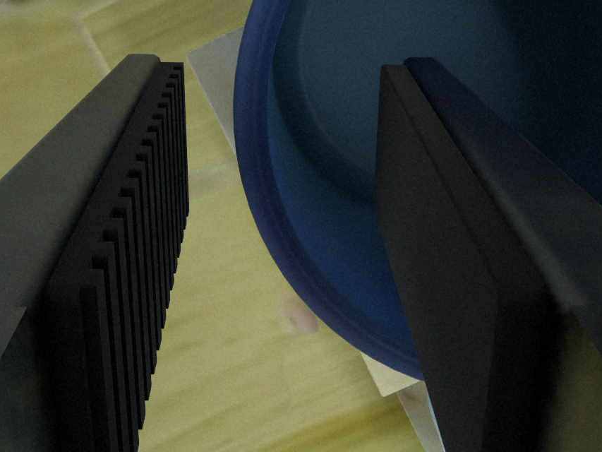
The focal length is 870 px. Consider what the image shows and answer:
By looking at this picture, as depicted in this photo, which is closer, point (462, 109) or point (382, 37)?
point (462, 109)

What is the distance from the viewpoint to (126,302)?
0.214 feet

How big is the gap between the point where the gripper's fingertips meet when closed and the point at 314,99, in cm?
8.7

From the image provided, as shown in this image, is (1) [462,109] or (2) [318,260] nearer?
(1) [462,109]

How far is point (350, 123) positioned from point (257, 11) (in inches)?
3.74

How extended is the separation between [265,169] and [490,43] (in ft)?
0.334

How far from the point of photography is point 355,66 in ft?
0.645

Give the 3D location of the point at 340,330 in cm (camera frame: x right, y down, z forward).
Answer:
(0.5, 1.4, 11.9)

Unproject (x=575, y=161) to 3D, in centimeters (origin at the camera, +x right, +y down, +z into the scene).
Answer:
(5.9, -1.4, 18.5)

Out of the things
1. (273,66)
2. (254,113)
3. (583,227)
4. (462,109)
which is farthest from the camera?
(273,66)

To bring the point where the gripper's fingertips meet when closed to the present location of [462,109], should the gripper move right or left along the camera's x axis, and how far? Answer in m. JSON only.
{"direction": "right", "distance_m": 0.019}

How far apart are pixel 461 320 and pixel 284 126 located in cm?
12.6

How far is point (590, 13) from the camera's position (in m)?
0.189

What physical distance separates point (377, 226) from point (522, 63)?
0.053m

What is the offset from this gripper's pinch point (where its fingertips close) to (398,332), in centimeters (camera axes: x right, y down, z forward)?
(1.6, 2.6, 0.9)

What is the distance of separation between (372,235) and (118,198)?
10.9 cm

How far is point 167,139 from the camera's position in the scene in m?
0.094

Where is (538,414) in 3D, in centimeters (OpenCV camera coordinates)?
(1.5, 1.2, 5.6)

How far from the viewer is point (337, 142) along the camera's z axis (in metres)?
0.202

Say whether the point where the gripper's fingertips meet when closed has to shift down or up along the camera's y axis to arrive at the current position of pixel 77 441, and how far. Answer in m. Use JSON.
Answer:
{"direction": "down", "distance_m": 0.025}

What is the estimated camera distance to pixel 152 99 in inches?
3.66

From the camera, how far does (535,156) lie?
0.247ft

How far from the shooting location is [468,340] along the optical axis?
2.46 inches

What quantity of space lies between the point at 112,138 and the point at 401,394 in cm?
29.1

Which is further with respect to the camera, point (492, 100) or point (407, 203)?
point (492, 100)

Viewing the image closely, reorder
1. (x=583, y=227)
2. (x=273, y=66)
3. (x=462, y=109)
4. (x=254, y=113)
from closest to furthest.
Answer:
(x=583, y=227)
(x=462, y=109)
(x=254, y=113)
(x=273, y=66)

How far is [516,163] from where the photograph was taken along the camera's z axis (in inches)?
2.89
